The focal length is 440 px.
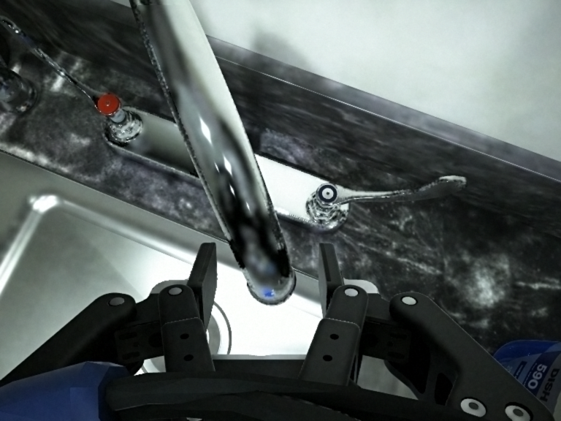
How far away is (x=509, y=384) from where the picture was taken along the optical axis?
4.36 inches

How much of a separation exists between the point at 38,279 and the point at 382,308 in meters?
0.529

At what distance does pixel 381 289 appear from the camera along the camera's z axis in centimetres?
40.7

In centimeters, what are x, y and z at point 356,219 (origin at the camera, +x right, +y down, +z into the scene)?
(7.3, 0.9, 42.4)

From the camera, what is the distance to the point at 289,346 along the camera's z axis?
0.536 meters

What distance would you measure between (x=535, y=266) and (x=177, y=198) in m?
0.346

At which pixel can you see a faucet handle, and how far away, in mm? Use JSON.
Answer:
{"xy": [436, 187], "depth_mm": 330}

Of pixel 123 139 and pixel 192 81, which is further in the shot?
pixel 123 139

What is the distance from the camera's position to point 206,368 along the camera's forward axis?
0.111m

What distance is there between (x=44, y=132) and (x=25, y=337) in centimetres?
26.1

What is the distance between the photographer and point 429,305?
14.2 centimetres

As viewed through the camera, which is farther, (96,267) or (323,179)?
(96,267)

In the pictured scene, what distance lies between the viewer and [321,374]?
109 mm

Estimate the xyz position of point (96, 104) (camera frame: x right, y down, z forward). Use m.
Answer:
(-0.160, -0.092, 0.382)

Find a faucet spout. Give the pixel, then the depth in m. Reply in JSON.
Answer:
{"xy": [192, 56], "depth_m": 0.128}

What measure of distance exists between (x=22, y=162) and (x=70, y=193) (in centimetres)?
8.7

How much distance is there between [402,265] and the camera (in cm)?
41.3

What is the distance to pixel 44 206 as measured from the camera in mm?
572

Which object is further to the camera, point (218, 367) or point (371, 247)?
point (371, 247)
